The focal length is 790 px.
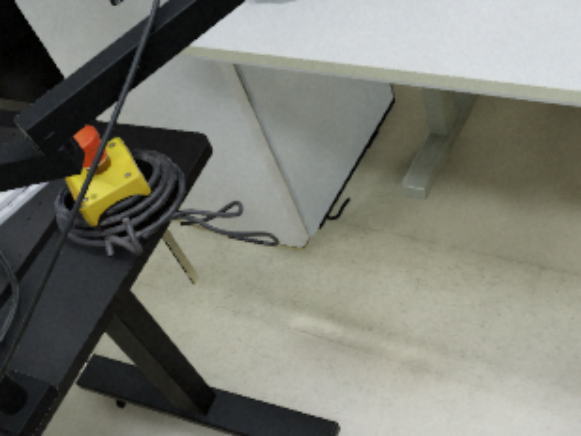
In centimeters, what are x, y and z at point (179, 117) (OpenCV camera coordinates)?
(-22.8, -20.4, 165.2)

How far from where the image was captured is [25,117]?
0.505 m

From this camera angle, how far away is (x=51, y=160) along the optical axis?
519mm

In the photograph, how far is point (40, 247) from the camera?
3.127 feet

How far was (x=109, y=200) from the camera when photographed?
35.02 inches

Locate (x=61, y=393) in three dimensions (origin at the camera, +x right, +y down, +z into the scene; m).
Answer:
(-0.240, 0.184, 0.821)

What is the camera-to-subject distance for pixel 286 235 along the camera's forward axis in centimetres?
183.7

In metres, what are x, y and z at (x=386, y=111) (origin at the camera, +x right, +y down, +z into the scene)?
(0.248, -0.272, 2.068)

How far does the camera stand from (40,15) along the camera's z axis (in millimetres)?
1619

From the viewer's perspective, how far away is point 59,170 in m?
0.528

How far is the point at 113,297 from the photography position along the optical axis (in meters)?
0.874

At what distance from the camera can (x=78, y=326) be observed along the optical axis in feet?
2.822
